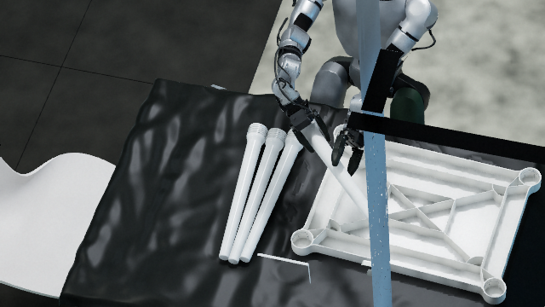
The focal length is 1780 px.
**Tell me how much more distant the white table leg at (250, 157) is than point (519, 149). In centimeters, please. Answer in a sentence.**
The offset in depth of the white table leg at (250, 157) relative to point (519, 149) is 163 cm.

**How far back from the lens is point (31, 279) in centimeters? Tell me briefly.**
The distance from the camera to point (31, 279) is 499 cm.

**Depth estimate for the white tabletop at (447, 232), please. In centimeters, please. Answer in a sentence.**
The camera sees the white tabletop at (447, 232) at a depth of 463 cm.

